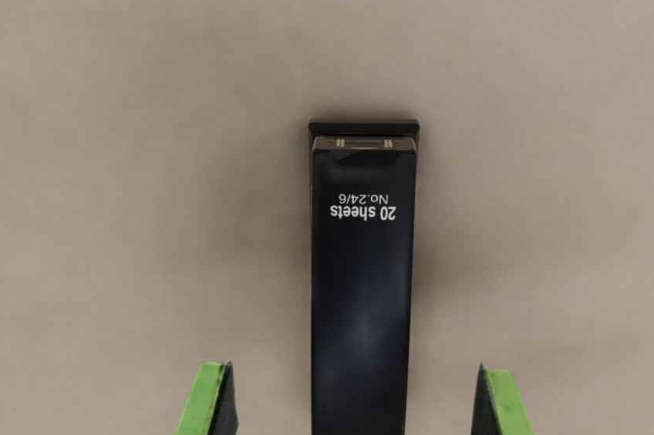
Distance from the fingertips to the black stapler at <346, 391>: 1.4cm.
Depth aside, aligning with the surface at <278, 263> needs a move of 2.7cm to the left and 0.2cm up.
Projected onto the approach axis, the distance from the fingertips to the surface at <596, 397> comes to 6.1cm.
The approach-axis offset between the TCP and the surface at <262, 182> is 6.1cm.
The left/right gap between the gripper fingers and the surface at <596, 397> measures 9.4cm to the right.
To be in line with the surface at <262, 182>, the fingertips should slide 3.1cm to the left.
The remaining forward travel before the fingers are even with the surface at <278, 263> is 6.1cm.
